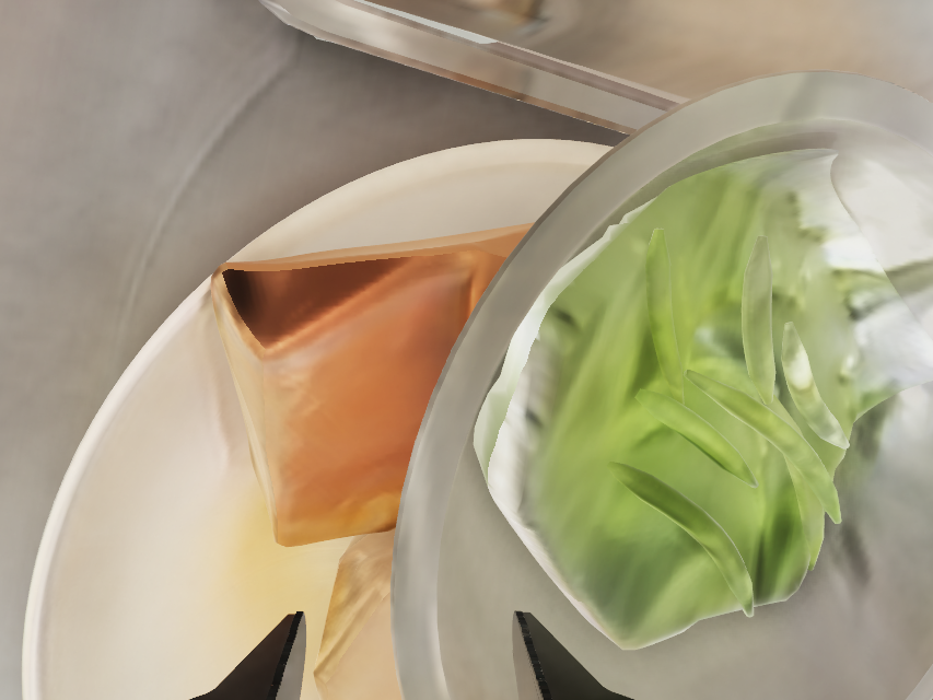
Q1. What offset, measured in the gripper's frame, separates the fingertips from the surface at 649,399?
A1. In the end effector's own frame, reaching the surface at 649,399 takes a move of 5.2 cm to the right, 1.3 cm up and 7.0 cm forward.

Q2. From the fingertips, how far forward (along the gripper axis) is the surface at 316,345?
A2. Measured along the approach axis, the fingertips are short of the surface at 316,345 by 7.2 cm.

Q3. Lateral offset, tool tip to the surface at 316,345?
A3. The lateral shift required before the jaws line up with the surface at 316,345 is 2.0 cm to the left.

Q4. Work out how the tool tip must move in its own frame to touch the surface at 713,34.
A4. From the current fingertip position, the surface at 713,34 is reached by moving 7.2 cm to the right, 8.9 cm up and 11.2 cm forward.

